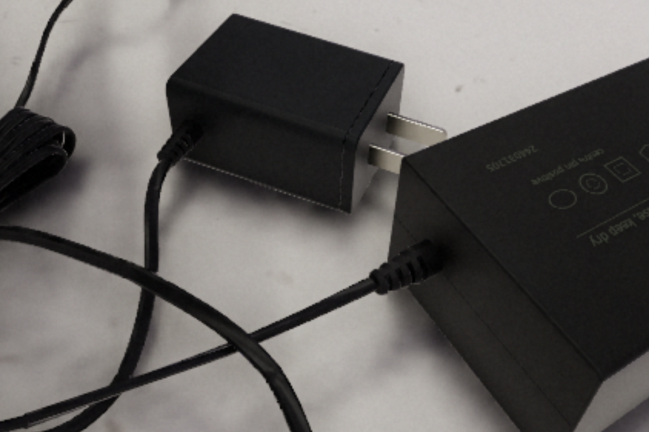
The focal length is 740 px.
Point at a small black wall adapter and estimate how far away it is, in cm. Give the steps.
Location: (343, 106)
Edge pixels: (167, 80), (392, 140)
Span in the image = sqrt((392 - 167)^2 + (140 - 80)^2) = 233 px
Real span: about 5.7 cm
Distance from the camera = focal length * real span / span in the image = 740 * 5.7 / 233 = 18.1 cm
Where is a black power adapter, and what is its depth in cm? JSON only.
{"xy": [632, 242], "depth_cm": 13.8}
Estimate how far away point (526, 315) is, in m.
0.13
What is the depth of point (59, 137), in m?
0.18
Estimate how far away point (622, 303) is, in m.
0.13
